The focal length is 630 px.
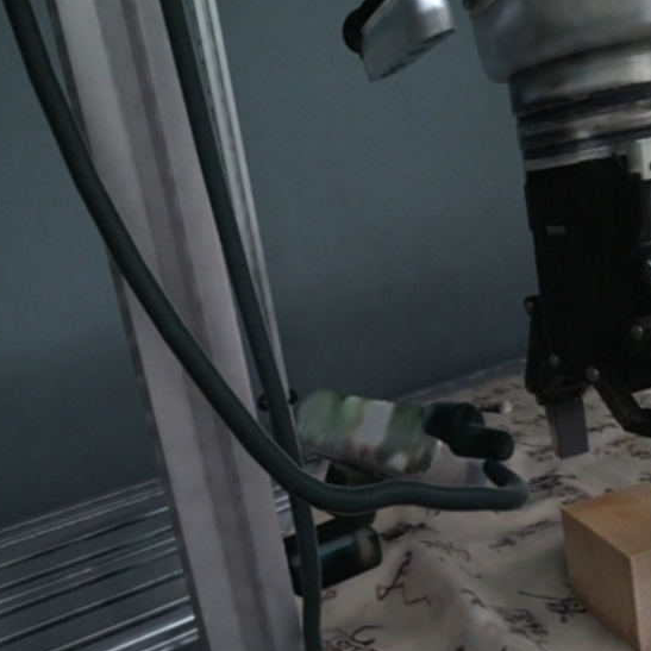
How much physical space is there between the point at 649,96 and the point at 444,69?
0.595 m

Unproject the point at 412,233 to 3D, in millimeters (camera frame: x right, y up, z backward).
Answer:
(114, 121, -830)

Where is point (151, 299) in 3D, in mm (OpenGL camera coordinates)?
(-39, 6, -139)

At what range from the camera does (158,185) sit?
18.0 centimetres

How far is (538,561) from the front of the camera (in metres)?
0.423

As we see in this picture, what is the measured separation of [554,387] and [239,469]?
234mm

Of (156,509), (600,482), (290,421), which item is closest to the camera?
(290,421)

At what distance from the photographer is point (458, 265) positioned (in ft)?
2.840

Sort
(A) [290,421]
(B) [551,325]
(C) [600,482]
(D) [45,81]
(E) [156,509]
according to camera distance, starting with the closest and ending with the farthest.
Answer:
(D) [45,81]
(A) [290,421]
(B) [551,325]
(C) [600,482]
(E) [156,509]

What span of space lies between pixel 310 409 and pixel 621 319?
0.156m

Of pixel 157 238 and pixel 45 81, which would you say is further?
pixel 157 238

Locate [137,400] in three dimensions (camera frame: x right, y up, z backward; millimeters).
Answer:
(-212, -84, -707)

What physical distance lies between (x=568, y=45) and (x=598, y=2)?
0.061ft

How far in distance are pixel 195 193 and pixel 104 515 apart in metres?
0.526

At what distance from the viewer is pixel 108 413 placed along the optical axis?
696 mm

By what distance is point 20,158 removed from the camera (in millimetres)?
632

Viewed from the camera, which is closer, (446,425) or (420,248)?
(446,425)

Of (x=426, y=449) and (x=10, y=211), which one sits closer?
(x=426, y=449)

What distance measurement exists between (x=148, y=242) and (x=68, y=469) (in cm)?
59.0

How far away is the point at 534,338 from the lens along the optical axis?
0.383 meters

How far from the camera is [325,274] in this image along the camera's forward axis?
78.5 centimetres

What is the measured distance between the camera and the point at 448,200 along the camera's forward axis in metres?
0.847

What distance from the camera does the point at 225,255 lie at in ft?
0.552
